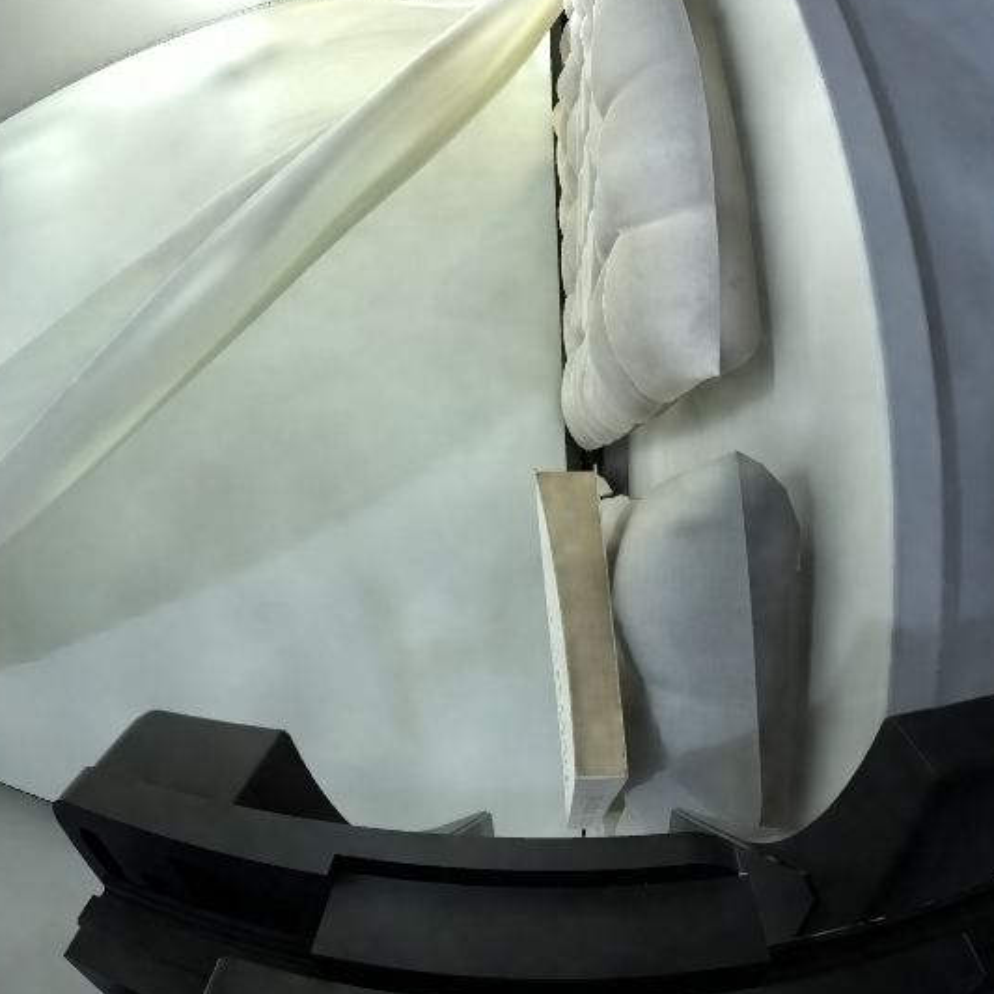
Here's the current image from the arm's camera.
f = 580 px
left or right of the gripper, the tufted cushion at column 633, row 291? right
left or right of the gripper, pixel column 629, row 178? right
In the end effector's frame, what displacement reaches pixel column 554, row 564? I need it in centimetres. 0.9 left, 3.0 up and 11.0 forward
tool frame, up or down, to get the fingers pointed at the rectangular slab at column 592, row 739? down
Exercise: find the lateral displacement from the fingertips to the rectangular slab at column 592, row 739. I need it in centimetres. 0.5 right
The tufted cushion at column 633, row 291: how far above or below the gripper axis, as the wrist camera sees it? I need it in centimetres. 13.9 up
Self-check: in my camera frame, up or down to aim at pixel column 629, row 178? up
